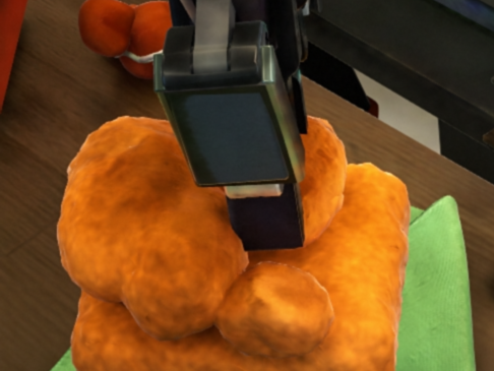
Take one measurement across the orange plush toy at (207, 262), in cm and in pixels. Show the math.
Physical size ≈ 10.9 cm
Opposite edges: (60, 262), (407, 262)
Size in the image = 407 − 60 = 347 px
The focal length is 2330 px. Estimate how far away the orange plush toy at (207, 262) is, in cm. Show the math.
Distance = focal length × physical size / size in the image = 2330 × 10.9 / 347 = 73.2 cm
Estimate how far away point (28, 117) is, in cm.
93.1
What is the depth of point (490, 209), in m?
0.857
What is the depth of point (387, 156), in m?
0.890
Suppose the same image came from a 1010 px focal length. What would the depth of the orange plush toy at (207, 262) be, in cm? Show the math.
Distance = focal length × physical size / size in the image = 1010 × 10.9 / 347 = 31.7 cm
